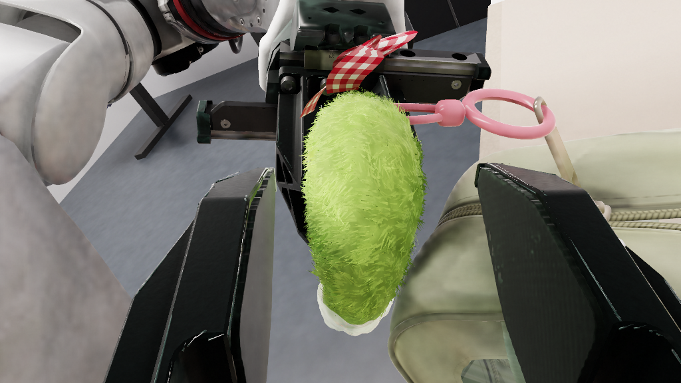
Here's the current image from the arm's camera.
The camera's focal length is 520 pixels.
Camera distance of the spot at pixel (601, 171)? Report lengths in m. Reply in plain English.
The depth of the spot at pixel (601, 171) is 0.153 metres.
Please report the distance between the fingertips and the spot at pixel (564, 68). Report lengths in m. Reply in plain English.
Right now, the spot at pixel (564, 68) is 0.431 metres from the gripper tips.
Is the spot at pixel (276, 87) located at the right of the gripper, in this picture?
no
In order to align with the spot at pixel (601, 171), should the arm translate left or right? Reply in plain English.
In the photo, the spot at pixel (601, 171) is found to the right of the gripper.
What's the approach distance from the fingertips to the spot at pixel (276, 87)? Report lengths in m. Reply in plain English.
Along the tool axis, the spot at pixel (276, 87) sits beyond the tool tip by 0.092 metres.
